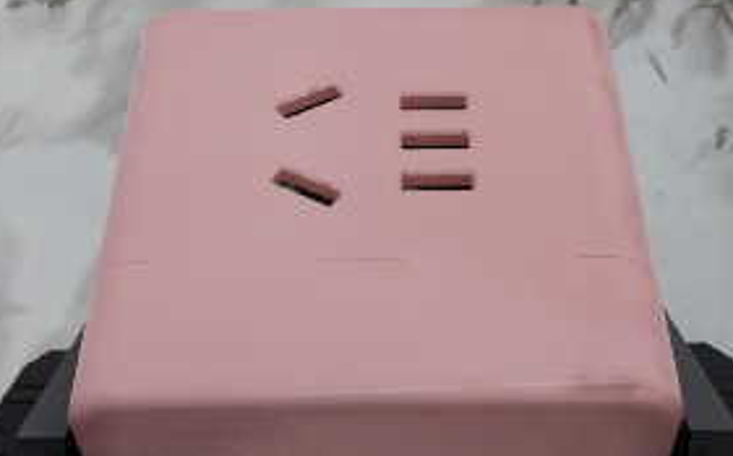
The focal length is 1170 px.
> Does the point at (x=384, y=246) lie farther from the camera than the point at (x=61, y=303)?
[1] Yes
[2] No
[2]
> Does the pink socket cube at (x=298, y=368) lie farther from the camera than the point at (x=324, y=42)?
[1] No
[2] Yes
[1]
> Does the point at (x=601, y=89) lie farther from the camera than the point at (x=473, y=321)?
[1] No
[2] Yes
[2]
> The point at (x=262, y=123) is how far from the camera?
[1] 54.7 centimeters
[2] 13.3 centimeters
[3] 6.5 centimeters
[4] 27.0 centimeters
[2]
